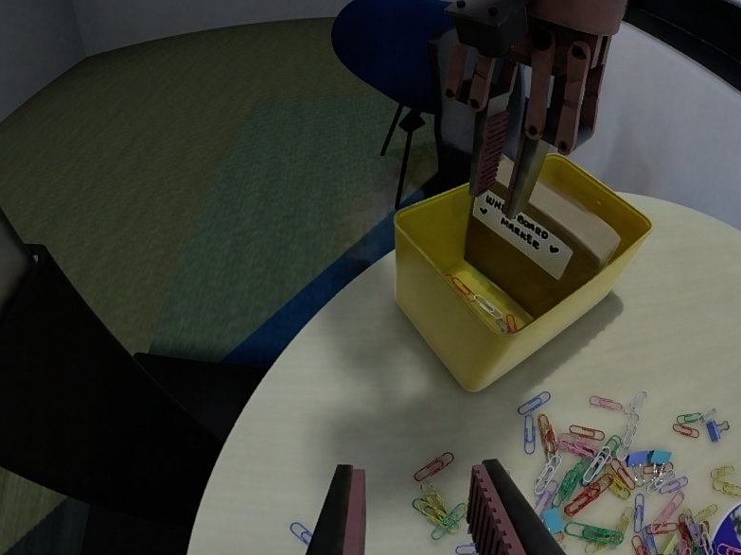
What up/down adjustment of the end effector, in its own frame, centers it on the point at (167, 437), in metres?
Down: 0.129 metres.
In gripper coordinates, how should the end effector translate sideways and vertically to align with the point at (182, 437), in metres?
Left: 0.220 metres / down: 0.143 metres.
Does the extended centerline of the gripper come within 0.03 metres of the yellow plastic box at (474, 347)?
Nope.
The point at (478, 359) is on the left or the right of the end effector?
Right.
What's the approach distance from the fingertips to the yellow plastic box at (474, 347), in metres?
0.162 metres.
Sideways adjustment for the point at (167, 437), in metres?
Left: 0.220 metres.
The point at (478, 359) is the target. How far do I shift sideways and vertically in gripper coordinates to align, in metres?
Right: 0.057 metres / down: 0.014 metres.
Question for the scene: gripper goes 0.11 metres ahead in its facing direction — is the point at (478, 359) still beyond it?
Yep.
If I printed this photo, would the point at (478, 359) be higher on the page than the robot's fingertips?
Yep.
